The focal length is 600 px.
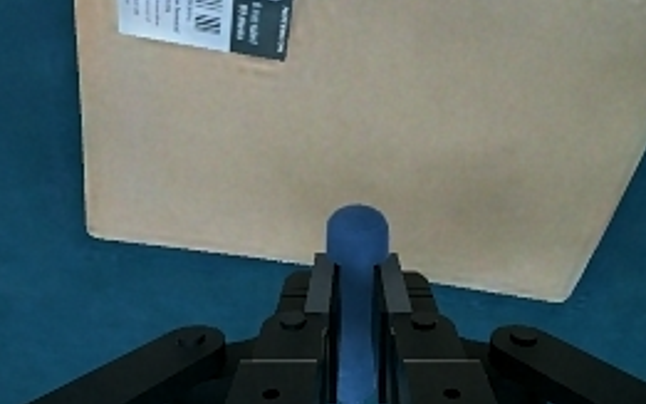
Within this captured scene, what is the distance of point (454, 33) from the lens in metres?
0.206

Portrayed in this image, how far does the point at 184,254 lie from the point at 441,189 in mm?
115

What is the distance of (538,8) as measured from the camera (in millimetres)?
199

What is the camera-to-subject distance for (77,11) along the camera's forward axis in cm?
20.9

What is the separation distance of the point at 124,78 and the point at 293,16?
0.064 metres

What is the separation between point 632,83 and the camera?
0.696 ft

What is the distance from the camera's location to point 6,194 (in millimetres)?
255

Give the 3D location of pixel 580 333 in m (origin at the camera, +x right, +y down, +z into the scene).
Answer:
(0.128, 0.065, 0.287)

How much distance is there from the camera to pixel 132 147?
23.6 centimetres

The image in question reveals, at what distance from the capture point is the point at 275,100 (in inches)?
8.78

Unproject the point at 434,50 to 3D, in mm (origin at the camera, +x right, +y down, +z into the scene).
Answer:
(39, -52, 210)

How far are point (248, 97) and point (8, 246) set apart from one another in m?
0.129

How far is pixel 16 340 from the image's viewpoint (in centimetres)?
29.9

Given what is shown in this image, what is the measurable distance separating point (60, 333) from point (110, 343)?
2.3 centimetres

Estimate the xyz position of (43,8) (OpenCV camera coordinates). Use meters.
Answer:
(-0.093, -0.064, 0.214)

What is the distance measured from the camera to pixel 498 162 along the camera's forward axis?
233mm

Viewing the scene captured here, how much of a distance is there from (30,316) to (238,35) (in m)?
0.173
